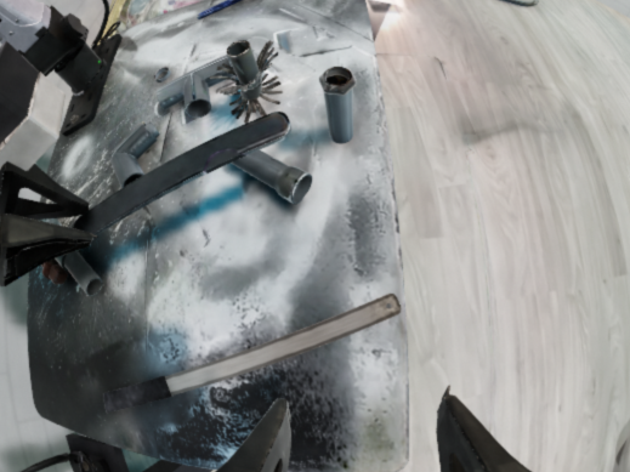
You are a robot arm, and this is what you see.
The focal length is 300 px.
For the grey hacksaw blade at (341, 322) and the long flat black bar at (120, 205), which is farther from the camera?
the grey hacksaw blade
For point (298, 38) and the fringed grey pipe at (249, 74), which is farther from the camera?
point (298, 38)
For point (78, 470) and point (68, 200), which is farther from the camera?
point (78, 470)
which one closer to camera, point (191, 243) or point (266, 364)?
point (266, 364)
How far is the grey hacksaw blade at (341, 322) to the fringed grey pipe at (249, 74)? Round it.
22 cm
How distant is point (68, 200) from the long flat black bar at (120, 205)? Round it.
4 cm
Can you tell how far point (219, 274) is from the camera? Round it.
25 cm
